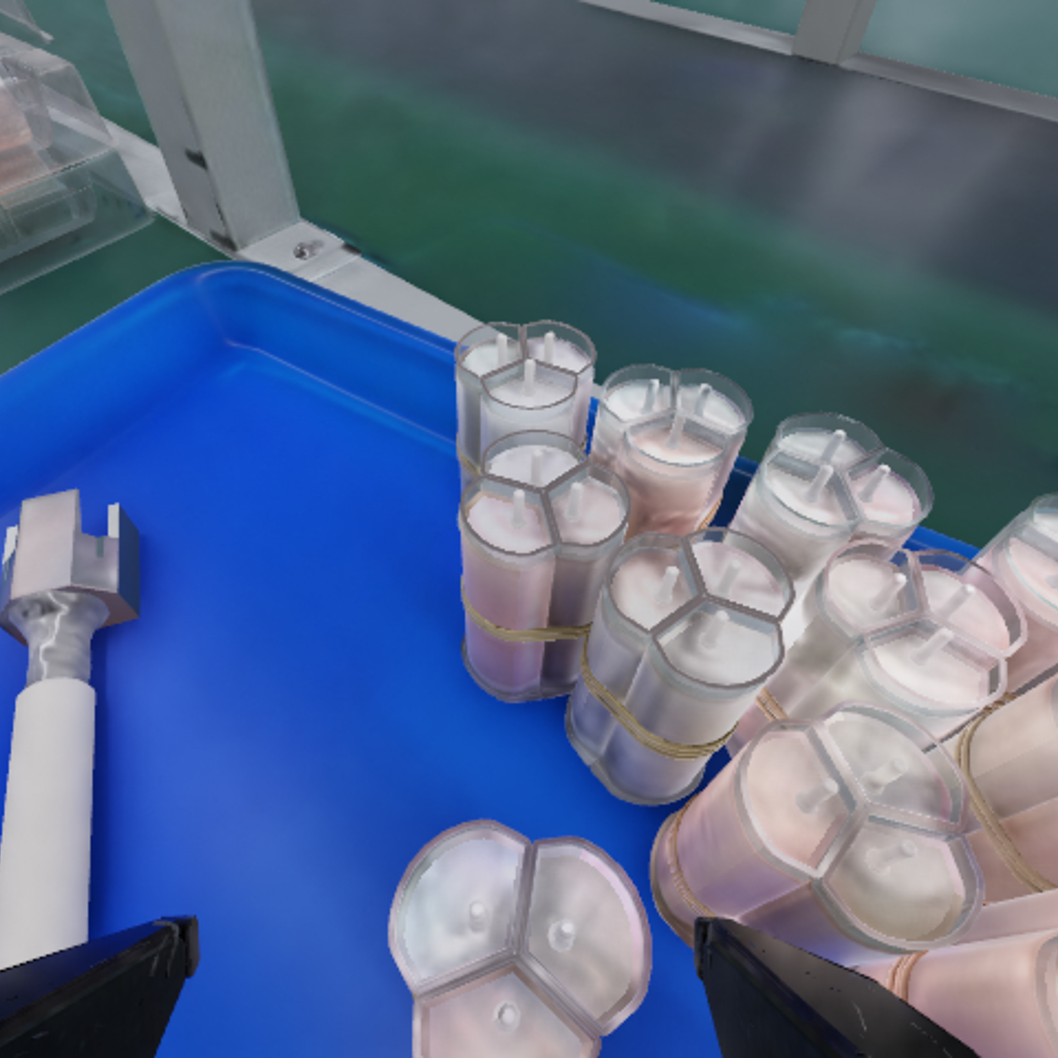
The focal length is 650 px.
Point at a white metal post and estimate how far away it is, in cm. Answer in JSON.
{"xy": [175, 67], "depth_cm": 24.7}
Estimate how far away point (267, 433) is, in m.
0.230
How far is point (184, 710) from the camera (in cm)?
16.8
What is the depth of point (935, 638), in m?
0.109
